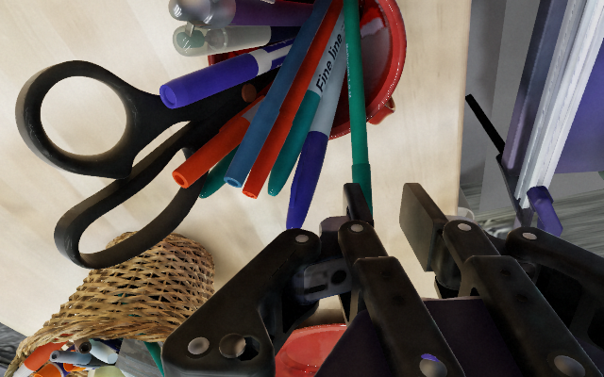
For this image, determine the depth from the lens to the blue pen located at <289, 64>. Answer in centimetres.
Approximately 17.1 centimetres.

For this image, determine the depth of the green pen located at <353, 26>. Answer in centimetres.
Approximately 19.4 centimetres.

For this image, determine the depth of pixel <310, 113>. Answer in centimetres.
Approximately 18.7 centimetres.

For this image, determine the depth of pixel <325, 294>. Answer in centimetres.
Approximately 12.0 centimetres.

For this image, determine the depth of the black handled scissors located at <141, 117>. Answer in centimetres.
Approximately 13.4 centimetres.

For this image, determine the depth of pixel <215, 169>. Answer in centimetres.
Approximately 17.0 centimetres.

